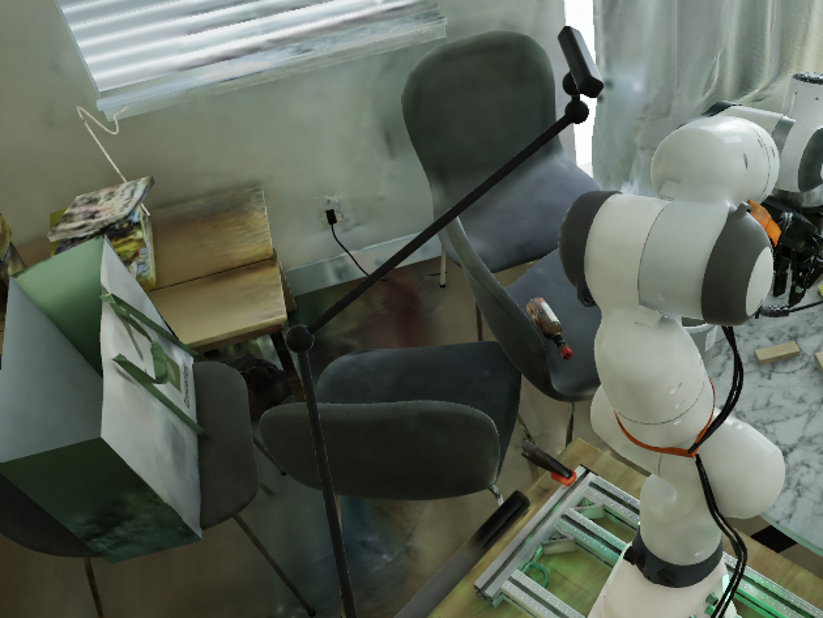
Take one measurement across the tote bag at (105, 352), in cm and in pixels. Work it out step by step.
Real size: about 63.9 cm
Opposite edges: (105, 233), (105, 559)
Size in the image = 559 - 233 = 326 px
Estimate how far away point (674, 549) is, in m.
1.280
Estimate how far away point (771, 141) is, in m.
1.064
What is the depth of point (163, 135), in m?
2.637
